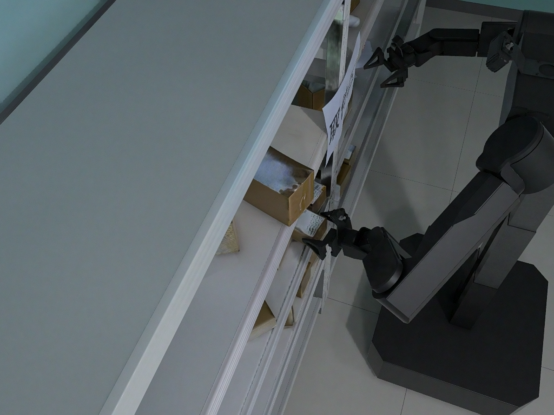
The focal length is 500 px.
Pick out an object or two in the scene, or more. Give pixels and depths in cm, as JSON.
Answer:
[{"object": "white paper sign", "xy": [333, 116], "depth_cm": 118.5}]

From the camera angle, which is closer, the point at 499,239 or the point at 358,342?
the point at 499,239

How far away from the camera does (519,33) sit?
1.17m

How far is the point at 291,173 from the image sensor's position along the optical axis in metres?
0.99

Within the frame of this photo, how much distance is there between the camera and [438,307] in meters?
1.99

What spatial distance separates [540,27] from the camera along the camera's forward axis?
115.9 cm

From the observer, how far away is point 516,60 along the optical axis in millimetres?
1040

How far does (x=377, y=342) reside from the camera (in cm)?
191.5

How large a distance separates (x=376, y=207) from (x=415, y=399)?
958 mm

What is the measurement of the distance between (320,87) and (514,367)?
1.25 meters

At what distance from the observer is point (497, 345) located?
1886 mm

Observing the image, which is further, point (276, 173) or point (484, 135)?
point (484, 135)

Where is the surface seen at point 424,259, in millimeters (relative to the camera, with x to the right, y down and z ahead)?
(289, 101, 976)

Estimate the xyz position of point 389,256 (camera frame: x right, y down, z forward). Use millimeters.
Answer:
(236, 104, 1044)

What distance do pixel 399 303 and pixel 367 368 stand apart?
1228 mm

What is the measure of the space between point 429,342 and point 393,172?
1.07 metres

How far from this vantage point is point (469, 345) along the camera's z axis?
1891mm

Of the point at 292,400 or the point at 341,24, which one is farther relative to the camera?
the point at 292,400
